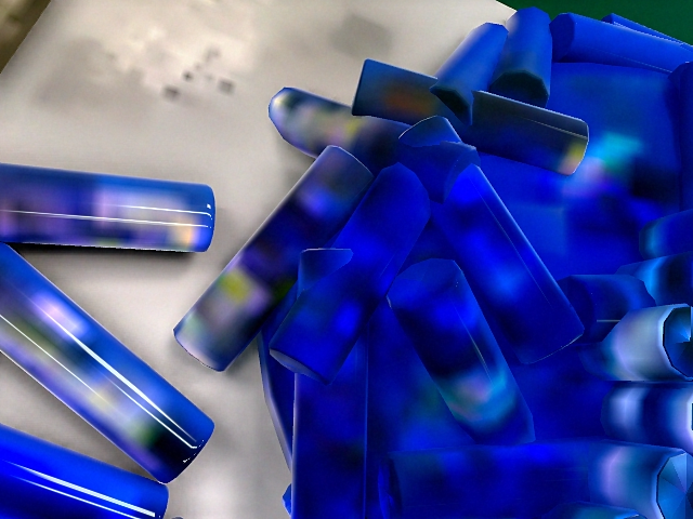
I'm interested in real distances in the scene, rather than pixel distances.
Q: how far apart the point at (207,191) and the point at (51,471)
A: 73 mm
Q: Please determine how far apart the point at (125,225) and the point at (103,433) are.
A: 49 mm
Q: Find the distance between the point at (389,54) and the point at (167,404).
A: 134 mm
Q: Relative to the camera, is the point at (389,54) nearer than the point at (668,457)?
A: no
